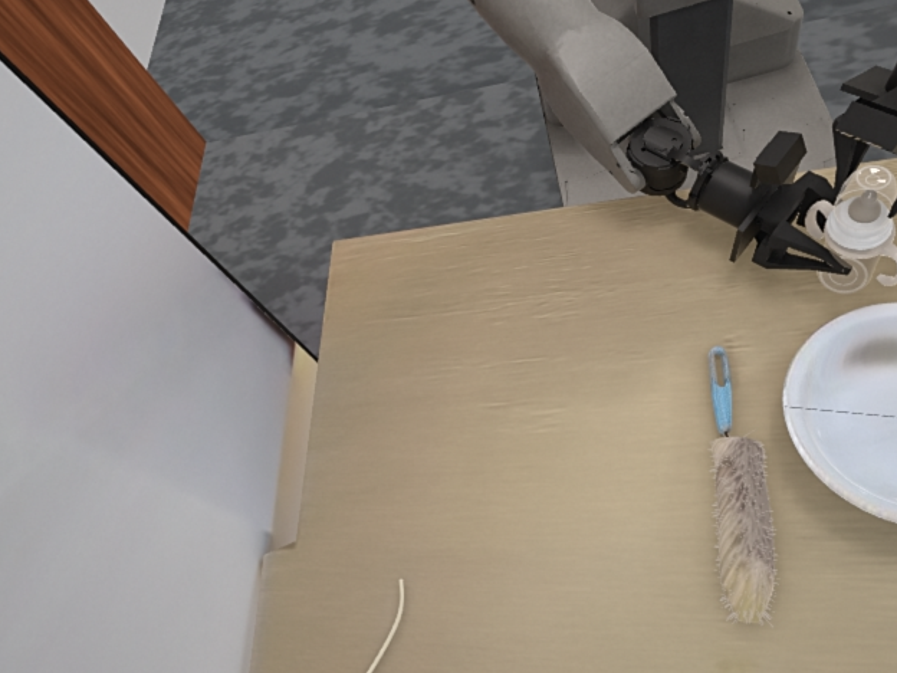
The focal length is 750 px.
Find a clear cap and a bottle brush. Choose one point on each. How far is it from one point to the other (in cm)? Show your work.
Clear cap: at (871, 191), depth ~ 62.7 cm
Bottle brush: at (738, 575), depth ~ 64.2 cm
Difference across the image ~ 34.3 cm
Depth difference = 64.2 - 62.7 = 1.5 cm
Distance = sqrt(difference across the image**2 + depth difference**2) = sqrt(34.3**2 + 1.5**2) = 34.3 cm
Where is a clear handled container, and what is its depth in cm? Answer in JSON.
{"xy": [871, 256], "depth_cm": 67.9}
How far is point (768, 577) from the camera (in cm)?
64.0
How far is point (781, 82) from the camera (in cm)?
143.9
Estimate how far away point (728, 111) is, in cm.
145.2
